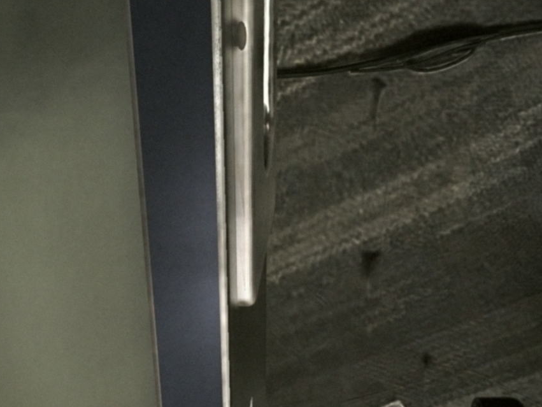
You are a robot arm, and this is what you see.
Which is nearest the camera out of the point at (37,291) and the point at (462,237)?

the point at (37,291)

How far is the point at (164,92) from where the picture was taken? [inches]

approx. 5.7 in

Compared with the point at (104,276), is the point at (253,87) farther from the camera?

no

Let me know the depth of the point at (242,353). [inches]

approx. 7.8 in

What's the camera depth reading for the point at (101,296)? [inches]

approx. 10.2 in

